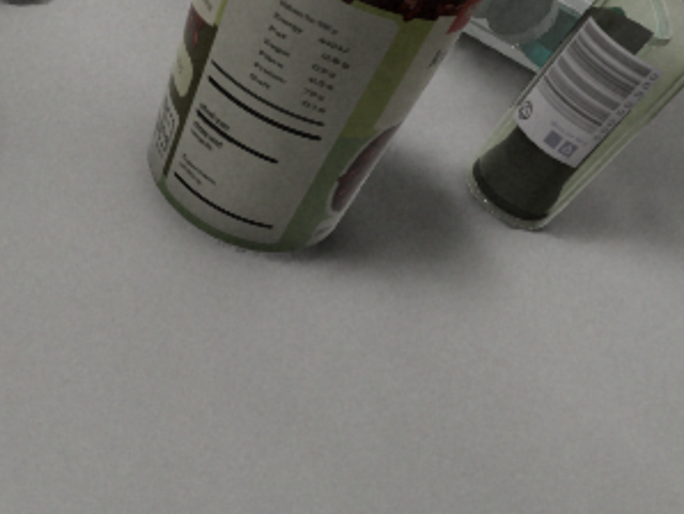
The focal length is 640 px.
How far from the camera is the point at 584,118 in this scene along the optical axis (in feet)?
0.770

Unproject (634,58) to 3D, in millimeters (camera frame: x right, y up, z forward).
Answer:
(96, 67, 217)

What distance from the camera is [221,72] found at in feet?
0.529

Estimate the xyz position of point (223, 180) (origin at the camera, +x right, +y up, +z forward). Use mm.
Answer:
(-35, 23, 181)

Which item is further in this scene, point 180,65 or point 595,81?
point 595,81

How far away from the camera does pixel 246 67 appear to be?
15.6 cm

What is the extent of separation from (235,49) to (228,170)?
0.037 metres

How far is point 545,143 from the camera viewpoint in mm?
246

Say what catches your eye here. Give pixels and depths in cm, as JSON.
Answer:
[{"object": "tin can", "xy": [258, 72], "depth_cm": 15.6}]

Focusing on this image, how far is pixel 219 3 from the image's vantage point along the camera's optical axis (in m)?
0.153

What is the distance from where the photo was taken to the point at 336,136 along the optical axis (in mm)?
169

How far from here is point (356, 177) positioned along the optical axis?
0.633 feet

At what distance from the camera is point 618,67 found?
221mm

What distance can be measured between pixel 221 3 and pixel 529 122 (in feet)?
0.457

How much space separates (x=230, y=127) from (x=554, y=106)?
130 millimetres

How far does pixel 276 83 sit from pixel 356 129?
0.026 metres
